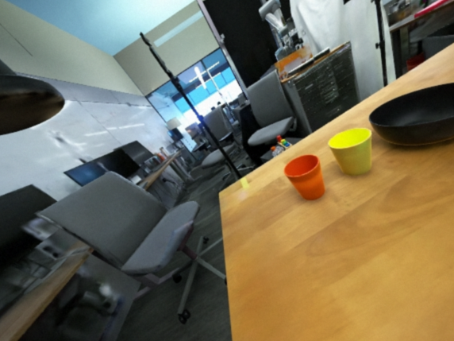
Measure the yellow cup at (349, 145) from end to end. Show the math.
Real size ≈ 10.3 cm
Edges: (349, 129), (349, 175)
Size in the image = 175 - 129 = 46 px
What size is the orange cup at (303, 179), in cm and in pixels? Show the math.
Real size ≈ 10.2 cm
Edges: (299, 156), (308, 200)
Size in the image = sqrt((308 - 299)^2 + (200 - 156)^2) = 45 px
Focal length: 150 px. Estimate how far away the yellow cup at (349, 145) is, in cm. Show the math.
Depth = focal length * real size / size in the image = 150 * 10.3 / 46 = 33.6 cm
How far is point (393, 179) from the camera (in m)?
0.284
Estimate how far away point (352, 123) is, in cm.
51.7
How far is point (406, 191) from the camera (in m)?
0.255
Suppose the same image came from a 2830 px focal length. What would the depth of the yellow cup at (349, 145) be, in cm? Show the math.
Depth = focal length * real size / size in the image = 2830 * 10.3 / 46 = 633.7 cm
